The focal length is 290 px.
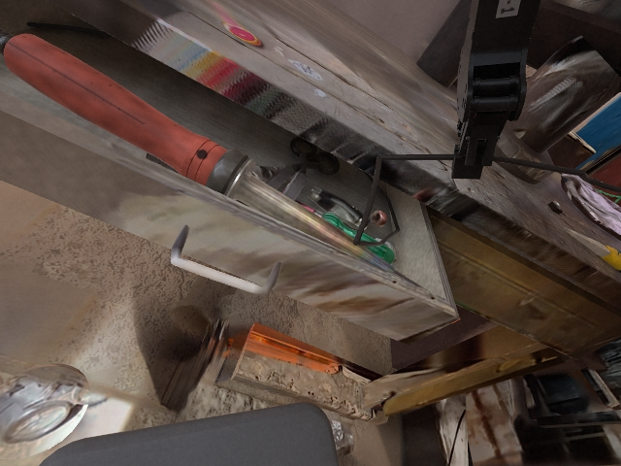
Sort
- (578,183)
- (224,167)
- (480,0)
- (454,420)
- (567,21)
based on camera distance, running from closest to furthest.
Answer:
1. (480,0)
2. (224,167)
3. (567,21)
4. (578,183)
5. (454,420)

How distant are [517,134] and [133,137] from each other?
45.3 centimetres

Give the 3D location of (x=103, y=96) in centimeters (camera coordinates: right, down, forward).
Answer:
(-13.0, -8.6, 18.4)

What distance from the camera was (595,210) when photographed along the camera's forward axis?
44.9 centimetres

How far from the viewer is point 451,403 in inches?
34.41

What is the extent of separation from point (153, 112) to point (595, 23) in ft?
1.52

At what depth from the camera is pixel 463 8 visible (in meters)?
0.53

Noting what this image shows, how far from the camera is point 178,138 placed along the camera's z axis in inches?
7.61

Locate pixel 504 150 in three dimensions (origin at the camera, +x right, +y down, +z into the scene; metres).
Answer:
(0.258, -0.109, 0.390)

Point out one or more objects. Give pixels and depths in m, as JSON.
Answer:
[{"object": "shiny silvery disc", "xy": [29, 398], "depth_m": 0.559}]

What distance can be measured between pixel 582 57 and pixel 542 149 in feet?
0.36

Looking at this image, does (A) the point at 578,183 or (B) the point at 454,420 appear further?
(B) the point at 454,420

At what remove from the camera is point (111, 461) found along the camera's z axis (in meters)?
0.42

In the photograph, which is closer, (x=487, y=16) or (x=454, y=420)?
(x=487, y=16)

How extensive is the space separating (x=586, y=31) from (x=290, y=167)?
372mm

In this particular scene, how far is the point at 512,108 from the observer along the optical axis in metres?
0.14

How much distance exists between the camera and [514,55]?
5.66 inches

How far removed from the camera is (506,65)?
160mm
